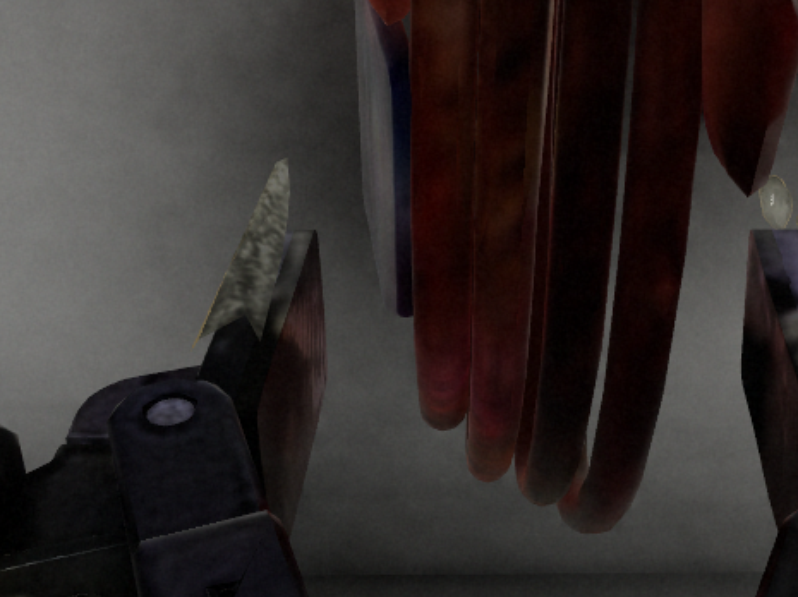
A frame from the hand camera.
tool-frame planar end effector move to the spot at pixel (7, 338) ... 13 cm left, then 10 cm down
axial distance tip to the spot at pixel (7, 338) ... 14 cm
